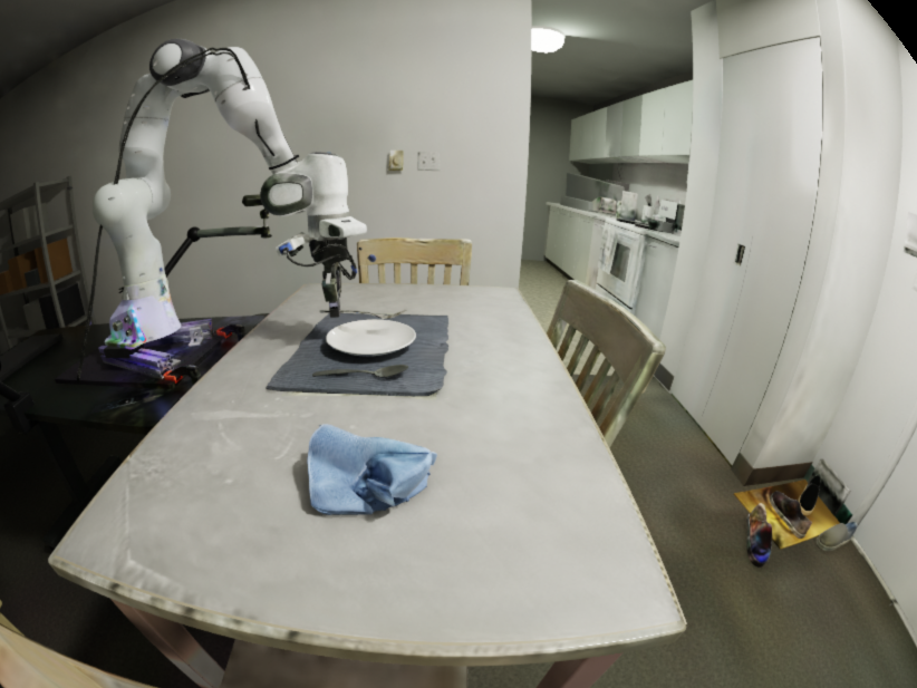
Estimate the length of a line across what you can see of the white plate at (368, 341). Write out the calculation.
Physical span ≈ 19.3 cm
Edge pixels: (326, 338), (414, 338)
Span in pixels = 414 - 326 = 88 px
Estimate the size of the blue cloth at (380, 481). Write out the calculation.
Physical span ≈ 14.5 cm
Edge pixels: (307, 465), (421, 491)
Span in pixels = √((421 - 307)² + (491 - 465)²) = 117 px
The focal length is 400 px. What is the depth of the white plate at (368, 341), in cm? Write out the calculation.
Depth = focal length × physical span / span in pixels = 400 × 19.3 / 88 = 87.7 cm
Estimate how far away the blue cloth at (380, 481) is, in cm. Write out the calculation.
Depth = focal length × physical span / span in pixels = 400 × 14.5 / 117 = 49.6 cm
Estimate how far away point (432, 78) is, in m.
1.632
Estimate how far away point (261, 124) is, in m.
0.660
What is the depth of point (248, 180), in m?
1.891
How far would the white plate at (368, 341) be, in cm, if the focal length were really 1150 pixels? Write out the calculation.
Depth = focal length × physical span / span in pixels = 1150 × 19.3 / 88 = 252.2 cm
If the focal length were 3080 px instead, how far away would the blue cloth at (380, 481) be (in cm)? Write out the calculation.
Depth = focal length × physical span / span in pixels = 3080 × 14.5 / 117 = 381.7 cm
